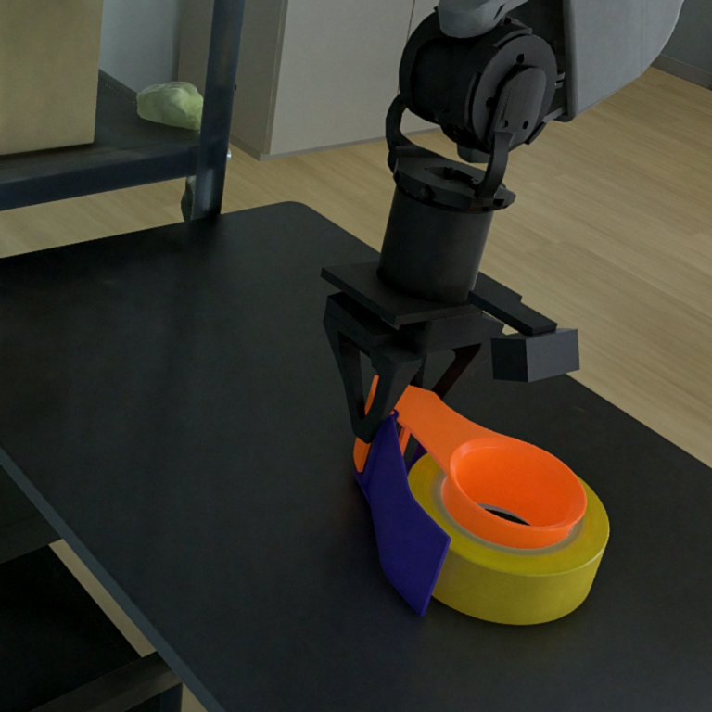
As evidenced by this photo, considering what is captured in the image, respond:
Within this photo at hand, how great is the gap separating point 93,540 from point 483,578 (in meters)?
0.213

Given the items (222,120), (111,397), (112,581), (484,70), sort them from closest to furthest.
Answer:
(484,70), (112,581), (111,397), (222,120)

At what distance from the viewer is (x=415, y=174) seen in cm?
59.3

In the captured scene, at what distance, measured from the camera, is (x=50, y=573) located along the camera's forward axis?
58.70 inches

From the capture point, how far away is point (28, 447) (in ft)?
2.161

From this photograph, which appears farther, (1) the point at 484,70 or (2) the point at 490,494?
(2) the point at 490,494

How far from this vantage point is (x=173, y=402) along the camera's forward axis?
721 mm

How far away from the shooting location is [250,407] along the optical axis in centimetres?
73.0

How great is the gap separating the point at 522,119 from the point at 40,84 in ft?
1.472

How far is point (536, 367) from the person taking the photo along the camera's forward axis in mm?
563

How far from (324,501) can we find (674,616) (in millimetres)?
212

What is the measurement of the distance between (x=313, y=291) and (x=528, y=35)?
36.8cm

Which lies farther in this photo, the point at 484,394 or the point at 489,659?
the point at 484,394

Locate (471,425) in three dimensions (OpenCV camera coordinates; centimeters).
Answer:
(6.9, 4.2, 65.2)

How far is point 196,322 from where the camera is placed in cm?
81.2

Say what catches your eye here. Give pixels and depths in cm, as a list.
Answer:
- black metal shelf rack (116,145): 92.2 cm

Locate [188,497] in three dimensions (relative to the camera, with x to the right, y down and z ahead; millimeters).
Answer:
(-98, 83, 643)

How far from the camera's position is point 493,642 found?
1.910 ft
